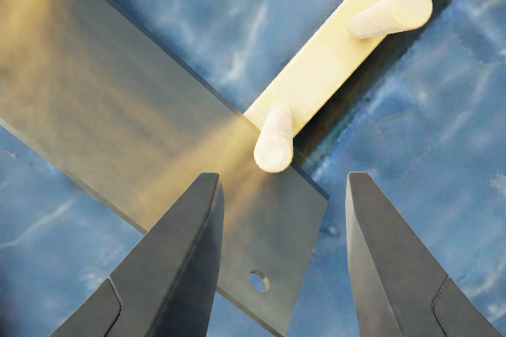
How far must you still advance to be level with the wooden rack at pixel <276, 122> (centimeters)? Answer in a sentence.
The forward offset of the wooden rack at pixel <276, 122> from the gripper's fingertips along the gripper's pointing direction is 2.9 cm.
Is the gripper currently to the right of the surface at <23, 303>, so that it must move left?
Yes
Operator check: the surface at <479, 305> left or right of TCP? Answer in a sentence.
In this image, the surface at <479, 305> sits on the gripper's right.
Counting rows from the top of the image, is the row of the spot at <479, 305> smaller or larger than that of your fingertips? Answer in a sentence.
The row number is larger for the spot at <479, 305>.
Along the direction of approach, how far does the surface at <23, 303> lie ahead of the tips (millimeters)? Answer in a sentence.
The surface at <23, 303> lies ahead of the gripper tips, along the gripper axis, by 57 mm.
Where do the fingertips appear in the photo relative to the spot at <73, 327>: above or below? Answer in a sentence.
The fingertips appear above the spot at <73, 327> in the photo.
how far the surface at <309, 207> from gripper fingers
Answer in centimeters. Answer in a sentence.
The surface at <309, 207> is located 8.0 cm from the end effector's fingertips.
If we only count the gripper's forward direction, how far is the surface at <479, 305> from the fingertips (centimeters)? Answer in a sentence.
Moving straight along its axis, the tool tip reaches the level of the surface at <479, 305> after 6.0 cm.
